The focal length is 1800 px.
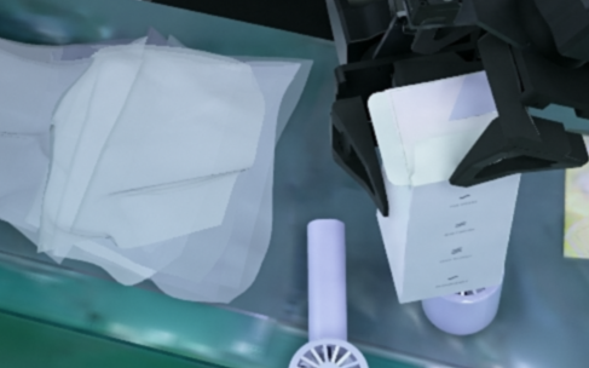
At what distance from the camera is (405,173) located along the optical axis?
42.88 inches

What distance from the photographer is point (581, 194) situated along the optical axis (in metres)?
1.372

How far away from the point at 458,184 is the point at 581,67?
103 millimetres

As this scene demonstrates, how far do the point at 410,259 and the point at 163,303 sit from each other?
0.244 m

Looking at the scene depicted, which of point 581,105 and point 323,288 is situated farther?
point 323,288

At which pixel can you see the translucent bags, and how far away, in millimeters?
(125, 184), 1293 millimeters

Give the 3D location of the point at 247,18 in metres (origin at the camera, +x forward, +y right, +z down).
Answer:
(2.068, -0.054, -0.190)

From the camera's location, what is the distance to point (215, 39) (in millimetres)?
1450

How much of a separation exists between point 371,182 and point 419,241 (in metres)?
0.070

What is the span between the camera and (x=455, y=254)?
3.858 ft

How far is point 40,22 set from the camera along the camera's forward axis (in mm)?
1462

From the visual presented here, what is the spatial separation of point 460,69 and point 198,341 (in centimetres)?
28.4

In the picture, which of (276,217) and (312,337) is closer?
(312,337)

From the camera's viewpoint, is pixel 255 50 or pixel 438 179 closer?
pixel 438 179

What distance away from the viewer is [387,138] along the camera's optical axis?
1.100 metres

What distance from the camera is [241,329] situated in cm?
132.4

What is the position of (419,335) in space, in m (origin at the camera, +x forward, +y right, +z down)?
(1.319, 0.091, 0.111)

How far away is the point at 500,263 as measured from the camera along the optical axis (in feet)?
3.941
